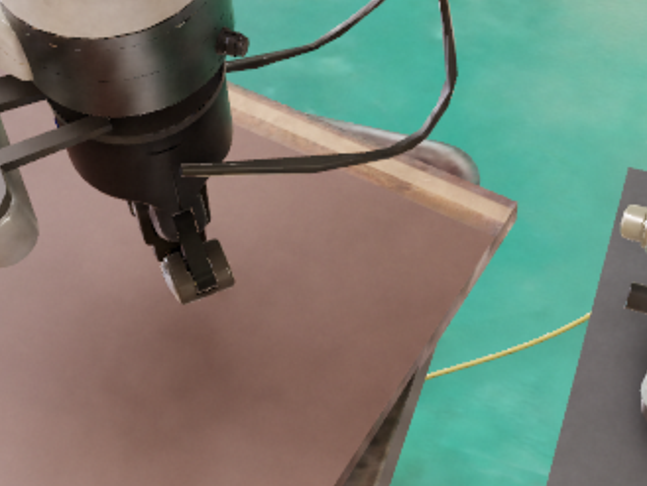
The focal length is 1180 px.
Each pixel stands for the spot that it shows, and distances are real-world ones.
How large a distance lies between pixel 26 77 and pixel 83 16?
0.199 ft

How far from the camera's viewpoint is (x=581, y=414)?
61.9cm

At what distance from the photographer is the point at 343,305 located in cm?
66.6

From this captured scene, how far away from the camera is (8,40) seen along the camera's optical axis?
0.444 m

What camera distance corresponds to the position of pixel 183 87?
456 millimetres

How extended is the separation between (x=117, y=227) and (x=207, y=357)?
0.111 m

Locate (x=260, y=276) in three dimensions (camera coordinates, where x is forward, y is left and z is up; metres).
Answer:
(0.681, 0.036, -0.019)

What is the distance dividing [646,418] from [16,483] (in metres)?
0.330

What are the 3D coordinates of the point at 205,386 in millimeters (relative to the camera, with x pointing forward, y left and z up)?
(641, 64, -78)

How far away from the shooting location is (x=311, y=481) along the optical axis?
0.605 m

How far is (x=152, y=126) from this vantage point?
1.551ft

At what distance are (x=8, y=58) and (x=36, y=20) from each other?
0.044 m

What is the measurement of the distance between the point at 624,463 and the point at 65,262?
1.100 ft

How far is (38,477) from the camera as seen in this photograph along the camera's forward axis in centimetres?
61.6

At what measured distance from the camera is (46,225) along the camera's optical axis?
2.344 ft

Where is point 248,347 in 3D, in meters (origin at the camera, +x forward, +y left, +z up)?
(0.654, 0.041, -0.058)

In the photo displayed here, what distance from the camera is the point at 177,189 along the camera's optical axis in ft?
1.671
